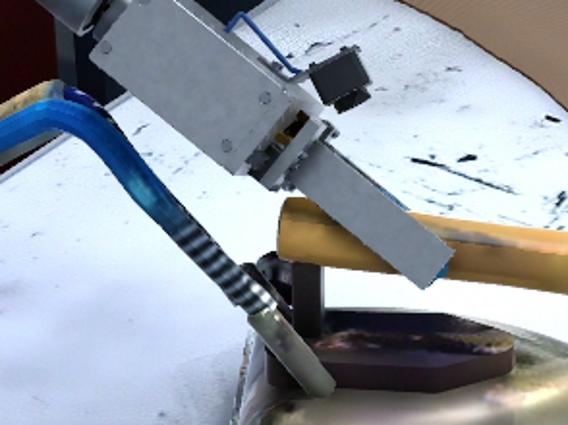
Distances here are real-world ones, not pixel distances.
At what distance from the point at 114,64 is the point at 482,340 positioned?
0.218 metres

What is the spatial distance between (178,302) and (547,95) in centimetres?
29.6

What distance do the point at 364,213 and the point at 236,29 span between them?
0.475m

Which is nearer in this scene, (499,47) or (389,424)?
(389,424)

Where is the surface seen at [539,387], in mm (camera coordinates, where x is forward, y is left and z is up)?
(1320, -117, -80)

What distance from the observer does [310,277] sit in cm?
131.3

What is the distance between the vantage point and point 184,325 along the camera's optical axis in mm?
1470

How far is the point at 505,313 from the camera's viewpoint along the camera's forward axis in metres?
1.471

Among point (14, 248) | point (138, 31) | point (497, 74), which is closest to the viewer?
point (138, 31)

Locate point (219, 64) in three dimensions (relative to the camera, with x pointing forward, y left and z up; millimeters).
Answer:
(1249, 28, 64)

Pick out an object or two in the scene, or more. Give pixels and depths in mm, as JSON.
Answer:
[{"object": "iron", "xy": [379, 398], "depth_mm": 1313}]

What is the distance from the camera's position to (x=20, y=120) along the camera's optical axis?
1316mm

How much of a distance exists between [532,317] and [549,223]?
0.093 m

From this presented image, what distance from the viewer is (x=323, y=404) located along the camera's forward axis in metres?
1.312

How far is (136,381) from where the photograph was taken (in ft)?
4.686

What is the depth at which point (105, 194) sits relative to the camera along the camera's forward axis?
1.584 m

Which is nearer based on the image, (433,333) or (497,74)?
(433,333)

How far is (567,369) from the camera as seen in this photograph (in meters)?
1.330
